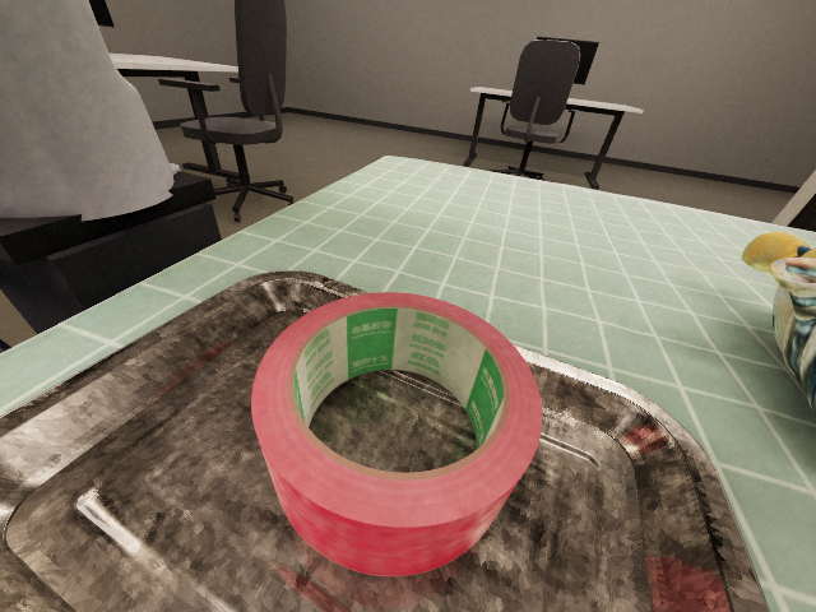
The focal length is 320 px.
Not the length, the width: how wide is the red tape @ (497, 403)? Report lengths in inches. 3.6 inches
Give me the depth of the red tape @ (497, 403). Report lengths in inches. 4.7 inches
